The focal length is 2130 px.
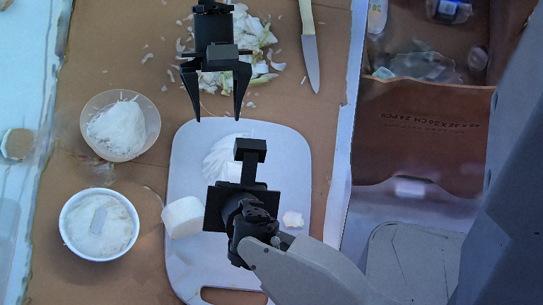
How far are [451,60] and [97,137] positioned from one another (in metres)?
1.171

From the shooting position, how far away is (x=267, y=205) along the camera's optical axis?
2.964 metres

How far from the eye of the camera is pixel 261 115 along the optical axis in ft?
10.569

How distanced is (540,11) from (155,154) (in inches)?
28.62

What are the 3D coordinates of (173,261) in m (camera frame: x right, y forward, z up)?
(-0.142, 3.089, -0.158)

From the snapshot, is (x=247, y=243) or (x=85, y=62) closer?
(x=247, y=243)

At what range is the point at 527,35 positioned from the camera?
2.751 meters

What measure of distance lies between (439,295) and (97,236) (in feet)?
2.733

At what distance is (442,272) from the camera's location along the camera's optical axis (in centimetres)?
367.9

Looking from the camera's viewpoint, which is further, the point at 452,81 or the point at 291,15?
the point at 452,81

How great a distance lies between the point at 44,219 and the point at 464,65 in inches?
50.93

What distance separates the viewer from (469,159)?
3.885m

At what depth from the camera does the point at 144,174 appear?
3.152 m

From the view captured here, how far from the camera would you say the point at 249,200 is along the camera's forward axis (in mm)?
2885

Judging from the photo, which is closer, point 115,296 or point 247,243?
point 247,243

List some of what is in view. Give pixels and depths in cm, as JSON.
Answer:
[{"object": "shredded food", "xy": [83, 214], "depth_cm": 305.2}, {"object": "small brown slab", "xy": [13, 149], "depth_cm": 313.2}]

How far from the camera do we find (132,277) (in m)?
3.076

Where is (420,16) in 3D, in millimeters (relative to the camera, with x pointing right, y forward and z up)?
(292, 4182, 267)
